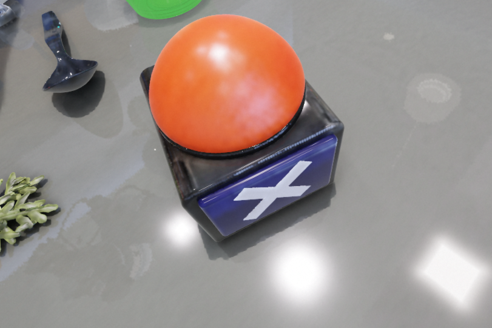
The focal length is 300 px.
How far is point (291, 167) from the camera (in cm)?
15.7
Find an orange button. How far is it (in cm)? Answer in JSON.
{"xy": [233, 111], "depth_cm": 13.7}
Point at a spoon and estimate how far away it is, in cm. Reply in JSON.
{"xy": [64, 77], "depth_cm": 31.5}
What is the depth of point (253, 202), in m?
0.169
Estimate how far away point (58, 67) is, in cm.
31.2
